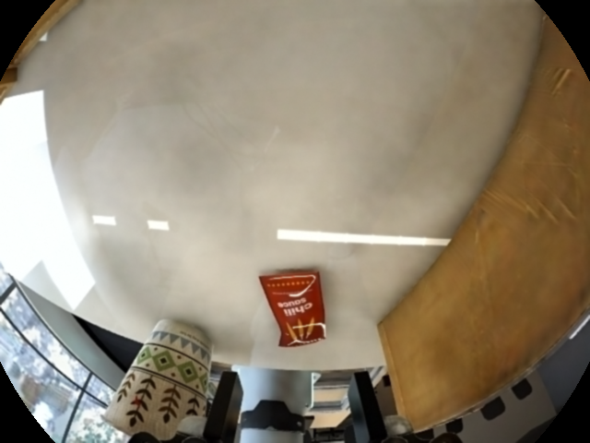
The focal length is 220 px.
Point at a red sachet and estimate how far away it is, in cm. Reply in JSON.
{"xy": [294, 312], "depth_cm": 14.4}
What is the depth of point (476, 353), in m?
0.073
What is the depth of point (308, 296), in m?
0.139
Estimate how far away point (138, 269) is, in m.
0.141
